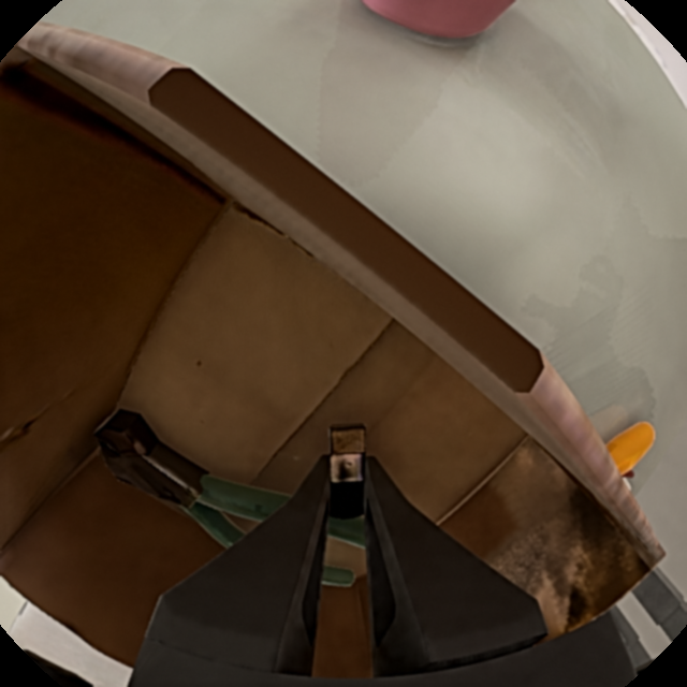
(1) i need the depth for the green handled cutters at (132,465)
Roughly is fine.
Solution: Close to 0.09 metres.
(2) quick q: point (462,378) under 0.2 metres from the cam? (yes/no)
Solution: yes
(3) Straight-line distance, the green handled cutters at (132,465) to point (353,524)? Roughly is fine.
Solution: My estimate is 0.09 metres.
